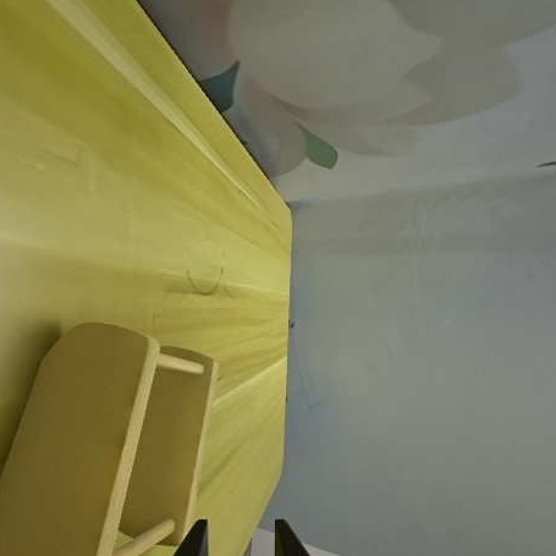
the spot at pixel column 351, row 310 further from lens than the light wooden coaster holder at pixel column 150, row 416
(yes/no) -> yes
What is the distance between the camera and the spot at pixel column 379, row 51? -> about 28 centimetres
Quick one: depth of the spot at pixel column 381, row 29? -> about 26 centimetres
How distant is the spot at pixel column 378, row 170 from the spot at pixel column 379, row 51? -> about 24 centimetres
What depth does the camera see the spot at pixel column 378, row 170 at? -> about 51 centimetres
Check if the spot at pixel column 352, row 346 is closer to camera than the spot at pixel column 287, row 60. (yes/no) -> no
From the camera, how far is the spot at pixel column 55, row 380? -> about 13 centimetres
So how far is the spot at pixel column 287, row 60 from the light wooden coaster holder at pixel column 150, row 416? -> about 32 centimetres
